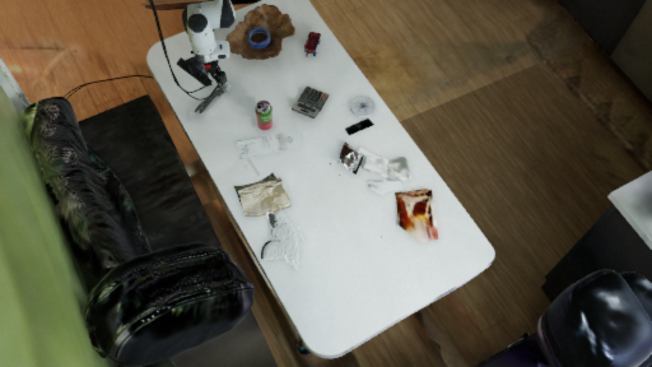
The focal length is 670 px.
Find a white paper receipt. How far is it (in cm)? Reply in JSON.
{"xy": [282, 139], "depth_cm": 259.2}
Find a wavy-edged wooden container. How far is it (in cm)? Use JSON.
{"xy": [256, 18], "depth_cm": 283.7}
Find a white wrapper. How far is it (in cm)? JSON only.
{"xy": [399, 162], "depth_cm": 254.9}
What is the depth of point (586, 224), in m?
3.27
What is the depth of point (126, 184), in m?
2.72
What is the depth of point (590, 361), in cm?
203.9
